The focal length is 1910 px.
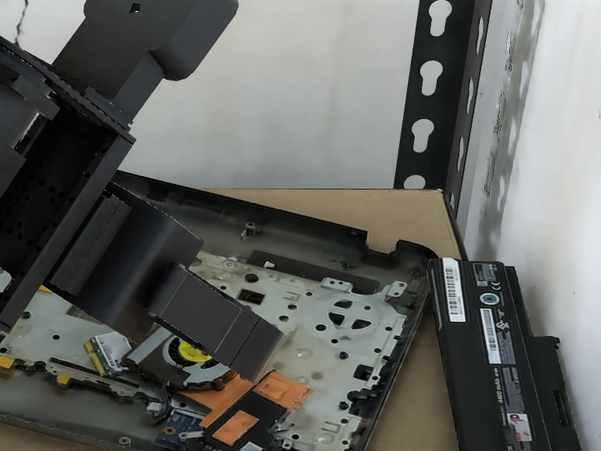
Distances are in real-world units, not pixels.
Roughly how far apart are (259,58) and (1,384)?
279mm

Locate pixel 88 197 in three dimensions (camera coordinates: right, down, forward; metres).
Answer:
(-0.087, -0.011, 0.785)

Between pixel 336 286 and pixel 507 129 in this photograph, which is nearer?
pixel 336 286

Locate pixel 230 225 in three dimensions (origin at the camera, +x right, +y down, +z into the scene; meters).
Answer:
(-0.039, 0.000, 1.053)

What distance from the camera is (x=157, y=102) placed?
3.669 feet

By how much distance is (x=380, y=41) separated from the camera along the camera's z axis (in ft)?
3.662

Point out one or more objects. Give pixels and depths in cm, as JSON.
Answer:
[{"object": "black laptop battery", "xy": [479, 315], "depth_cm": 97.5}]

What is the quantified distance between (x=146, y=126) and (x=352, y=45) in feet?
0.426

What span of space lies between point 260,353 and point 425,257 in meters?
0.182

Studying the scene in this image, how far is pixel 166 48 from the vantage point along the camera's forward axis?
0.780 metres

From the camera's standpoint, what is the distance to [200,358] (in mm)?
936

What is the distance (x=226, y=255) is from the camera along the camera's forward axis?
1.030m

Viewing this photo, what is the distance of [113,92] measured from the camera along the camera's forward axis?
0.777 metres

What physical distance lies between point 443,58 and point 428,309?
0.145 m

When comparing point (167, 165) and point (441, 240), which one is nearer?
point (441, 240)

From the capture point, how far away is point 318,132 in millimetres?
1147

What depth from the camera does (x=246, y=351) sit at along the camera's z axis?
867 mm

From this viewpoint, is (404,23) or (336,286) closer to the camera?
(336,286)
